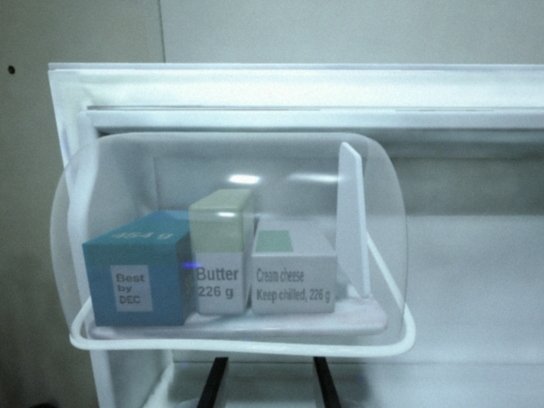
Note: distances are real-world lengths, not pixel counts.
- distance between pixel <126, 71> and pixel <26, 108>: 738 mm
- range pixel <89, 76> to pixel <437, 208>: 357 mm
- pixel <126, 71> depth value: 195 mm
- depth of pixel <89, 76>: 196 mm
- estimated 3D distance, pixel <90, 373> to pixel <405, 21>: 1318 mm
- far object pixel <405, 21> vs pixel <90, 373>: pixel <90, 373>
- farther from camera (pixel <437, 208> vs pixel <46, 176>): pixel <46, 176>
